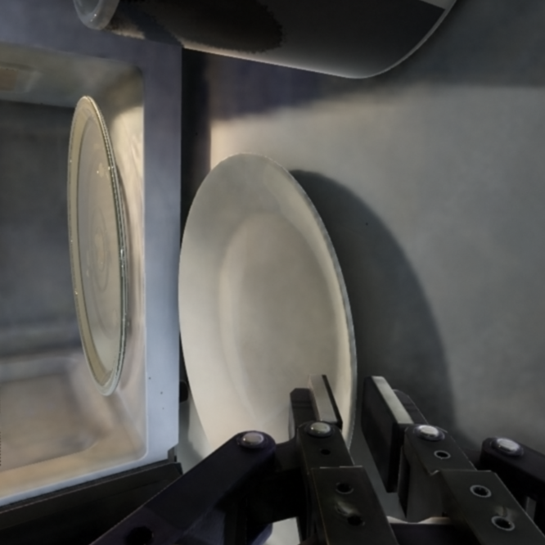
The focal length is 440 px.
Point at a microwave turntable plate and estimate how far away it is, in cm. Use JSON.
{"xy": [96, 158], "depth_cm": 39.1}
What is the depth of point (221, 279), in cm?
29.7
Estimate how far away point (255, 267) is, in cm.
25.2
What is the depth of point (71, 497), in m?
0.307
